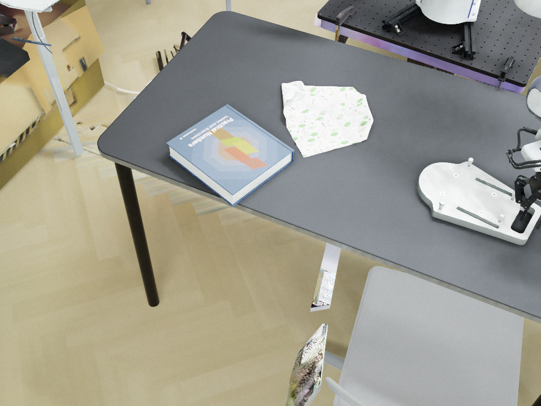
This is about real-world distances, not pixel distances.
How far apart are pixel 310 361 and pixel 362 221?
348mm

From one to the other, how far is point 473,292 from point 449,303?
1.130 ft

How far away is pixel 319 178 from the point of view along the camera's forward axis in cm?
154.1

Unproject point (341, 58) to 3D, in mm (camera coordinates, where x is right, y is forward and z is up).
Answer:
(204, 1844, 416)

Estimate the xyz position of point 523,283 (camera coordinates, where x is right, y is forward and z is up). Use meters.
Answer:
(0.539, 1.356, -0.170)

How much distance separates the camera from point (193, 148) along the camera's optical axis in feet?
5.052

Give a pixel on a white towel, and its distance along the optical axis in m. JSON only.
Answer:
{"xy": [310, 111], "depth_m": 1.692}

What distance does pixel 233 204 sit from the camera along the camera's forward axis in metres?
1.480

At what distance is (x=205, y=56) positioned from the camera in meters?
1.843

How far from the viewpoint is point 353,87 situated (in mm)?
1751

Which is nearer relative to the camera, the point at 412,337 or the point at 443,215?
the point at 443,215

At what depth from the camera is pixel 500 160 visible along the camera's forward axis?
158.8cm

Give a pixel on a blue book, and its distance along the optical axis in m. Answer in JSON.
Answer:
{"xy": [217, 145], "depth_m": 1.547}

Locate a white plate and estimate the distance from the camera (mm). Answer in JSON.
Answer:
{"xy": [459, 193], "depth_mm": 1486}

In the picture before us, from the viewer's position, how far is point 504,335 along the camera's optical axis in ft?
5.290

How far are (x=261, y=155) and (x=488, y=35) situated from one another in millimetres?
856

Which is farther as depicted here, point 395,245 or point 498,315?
point 498,315

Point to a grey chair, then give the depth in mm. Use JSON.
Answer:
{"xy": [330, 381], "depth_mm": 1230}

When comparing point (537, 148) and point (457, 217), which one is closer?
point (537, 148)

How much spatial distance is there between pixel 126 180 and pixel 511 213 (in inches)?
37.67

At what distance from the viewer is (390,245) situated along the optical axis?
141.5 cm
